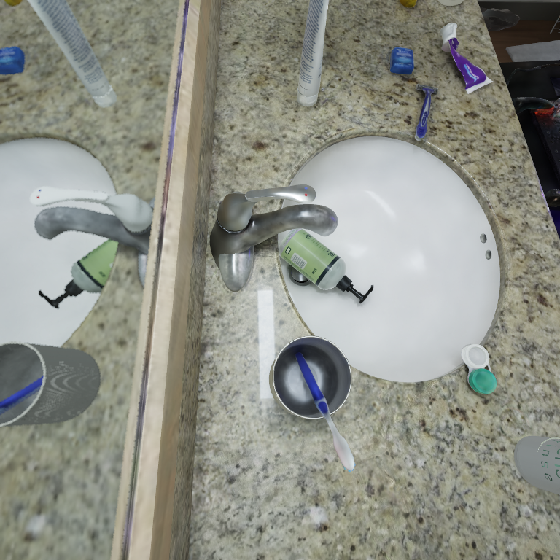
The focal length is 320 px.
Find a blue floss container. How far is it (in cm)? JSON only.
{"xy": [398, 64], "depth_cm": 58.8}
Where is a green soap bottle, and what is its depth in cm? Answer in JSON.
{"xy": [300, 248], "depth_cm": 57.1}
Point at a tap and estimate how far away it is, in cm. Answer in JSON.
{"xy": [233, 256], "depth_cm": 45.0}
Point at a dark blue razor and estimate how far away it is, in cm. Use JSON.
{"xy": [420, 130], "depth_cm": 54.3}
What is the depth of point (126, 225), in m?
0.246
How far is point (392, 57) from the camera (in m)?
0.597
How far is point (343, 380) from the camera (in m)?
0.358
